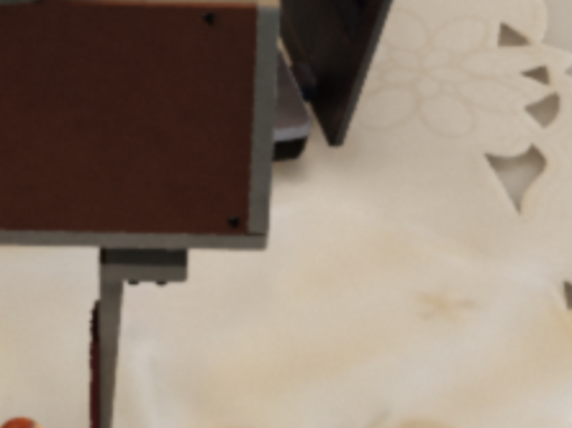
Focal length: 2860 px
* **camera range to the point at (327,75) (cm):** 106.5
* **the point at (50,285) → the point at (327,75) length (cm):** 14.3
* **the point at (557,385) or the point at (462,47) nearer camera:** point at (557,385)
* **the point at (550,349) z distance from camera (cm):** 97.4
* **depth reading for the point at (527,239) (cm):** 102.7
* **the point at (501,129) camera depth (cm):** 108.4
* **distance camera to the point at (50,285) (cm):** 99.4
